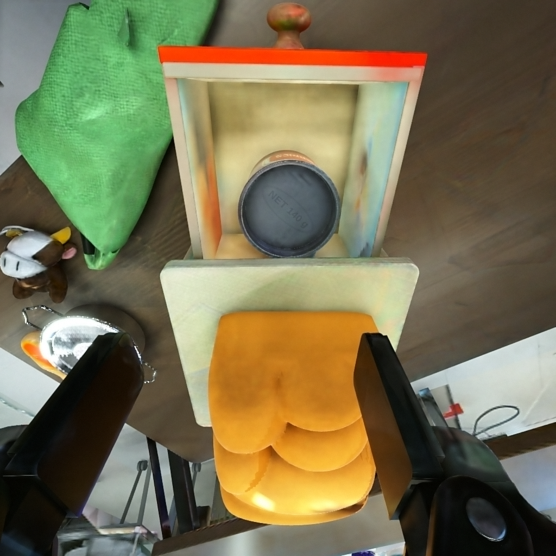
How far from the camera would you say the silver metal pot at pixel (117,317) is?
Answer:
29.6 centimeters
How far from the camera would you say the spot at (337,29) is?
Answer:
19.0 centimeters
How far from the camera would you say the spot at (94,443) is?
Answer:
6.8 centimeters
How far from the camera would you say the spot at (435,241) is?
Answer:
27.4 centimeters
